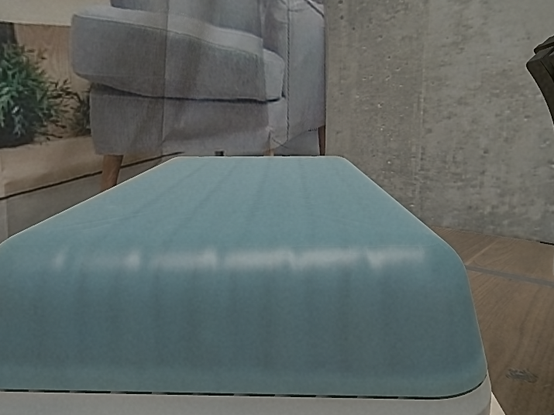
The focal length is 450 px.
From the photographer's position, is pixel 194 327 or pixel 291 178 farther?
pixel 291 178

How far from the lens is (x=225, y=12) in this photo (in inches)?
28.29

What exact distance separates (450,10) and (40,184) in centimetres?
78.4

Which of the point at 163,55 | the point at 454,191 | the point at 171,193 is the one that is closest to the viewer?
the point at 171,193

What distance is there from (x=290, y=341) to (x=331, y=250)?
0.043 ft

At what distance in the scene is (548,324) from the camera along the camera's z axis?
49.6 cm

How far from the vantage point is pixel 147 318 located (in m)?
0.06

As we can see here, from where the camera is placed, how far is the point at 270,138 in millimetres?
853

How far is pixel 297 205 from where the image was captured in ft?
0.27

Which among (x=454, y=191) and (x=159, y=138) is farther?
(x=454, y=191)

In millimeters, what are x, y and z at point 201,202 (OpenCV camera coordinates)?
(-15, -1, 86)

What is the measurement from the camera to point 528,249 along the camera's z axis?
769 mm

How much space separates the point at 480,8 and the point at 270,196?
897 millimetres

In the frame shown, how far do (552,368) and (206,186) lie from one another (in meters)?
0.43

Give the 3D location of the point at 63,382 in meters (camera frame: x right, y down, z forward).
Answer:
(-0.029, 0.023, 0.061)

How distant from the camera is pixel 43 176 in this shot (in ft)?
1.64

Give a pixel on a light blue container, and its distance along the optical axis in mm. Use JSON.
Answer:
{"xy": [324, 347], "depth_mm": 60}

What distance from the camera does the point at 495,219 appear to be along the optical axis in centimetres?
85.9
